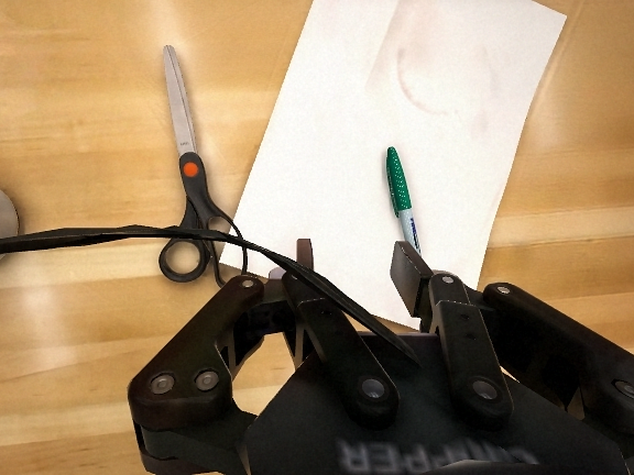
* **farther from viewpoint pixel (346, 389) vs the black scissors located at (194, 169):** black scissors located at (194, 169)
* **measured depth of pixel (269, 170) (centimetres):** 25.9
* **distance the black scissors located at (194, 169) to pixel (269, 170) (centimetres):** 5.9
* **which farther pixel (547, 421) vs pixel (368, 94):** pixel (368, 94)
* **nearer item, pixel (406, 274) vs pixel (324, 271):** pixel (406, 274)
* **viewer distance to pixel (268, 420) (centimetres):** 6.9
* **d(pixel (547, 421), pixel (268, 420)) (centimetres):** 6.3
